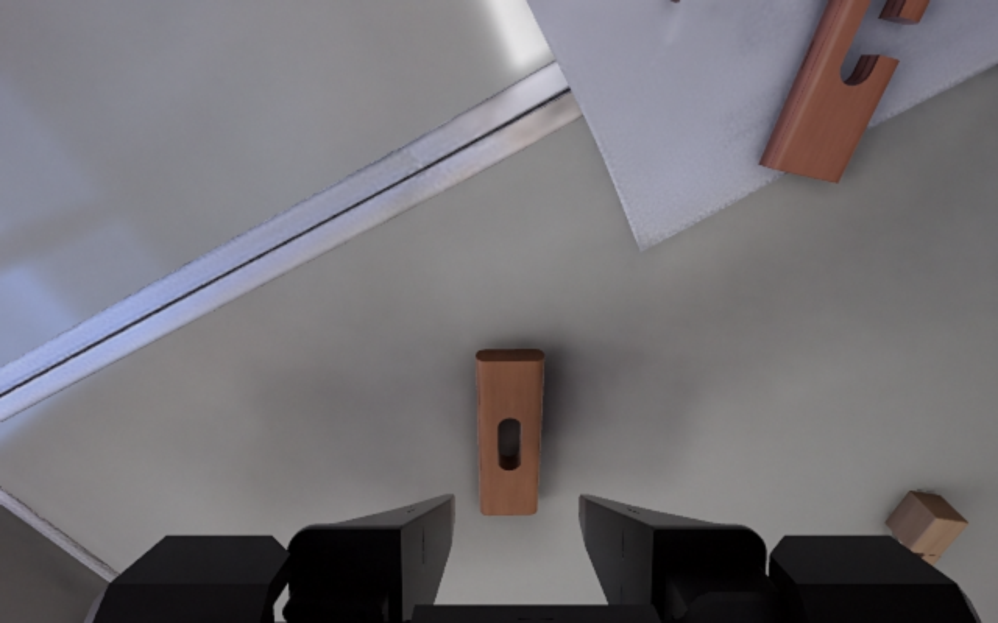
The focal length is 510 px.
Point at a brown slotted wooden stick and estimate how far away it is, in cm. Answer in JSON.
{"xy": [507, 393], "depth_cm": 21.4}
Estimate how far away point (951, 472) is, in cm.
25.4
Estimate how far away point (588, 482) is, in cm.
25.2
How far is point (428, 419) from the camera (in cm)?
23.3
